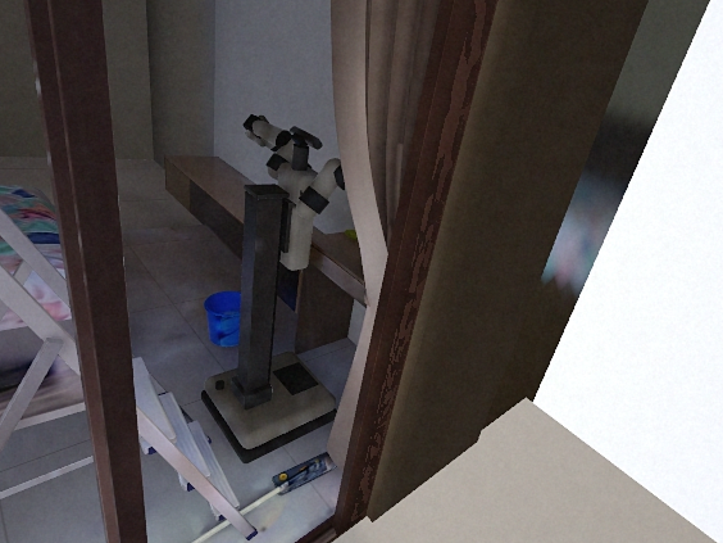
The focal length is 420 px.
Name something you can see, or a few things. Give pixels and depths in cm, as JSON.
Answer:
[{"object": "flat mop", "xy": [313, 471], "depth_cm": 200.3}, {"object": "step ladder", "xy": [182, 438], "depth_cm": 163.4}]

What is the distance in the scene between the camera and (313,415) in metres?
2.128

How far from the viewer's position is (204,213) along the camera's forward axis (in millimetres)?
3426

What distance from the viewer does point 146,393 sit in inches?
59.65

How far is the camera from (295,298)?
101.93 inches

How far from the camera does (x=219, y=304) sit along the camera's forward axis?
9.240ft

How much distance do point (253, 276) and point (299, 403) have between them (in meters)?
0.725

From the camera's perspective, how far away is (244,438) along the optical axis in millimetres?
1954

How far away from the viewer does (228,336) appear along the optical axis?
2.694 m

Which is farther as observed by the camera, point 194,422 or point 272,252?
point 194,422

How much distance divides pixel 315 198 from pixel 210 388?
1150mm

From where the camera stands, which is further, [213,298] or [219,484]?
[213,298]

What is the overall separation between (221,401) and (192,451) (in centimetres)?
53.5

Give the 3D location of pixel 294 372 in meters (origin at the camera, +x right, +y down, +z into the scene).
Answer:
(-0.344, 0.529, 2.315)

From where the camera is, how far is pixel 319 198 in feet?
5.259

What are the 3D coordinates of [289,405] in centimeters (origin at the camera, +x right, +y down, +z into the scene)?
(-33.9, 63.8, 212.5)

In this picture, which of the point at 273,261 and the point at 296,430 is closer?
the point at 273,261

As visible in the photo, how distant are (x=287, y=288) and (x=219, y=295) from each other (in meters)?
0.449
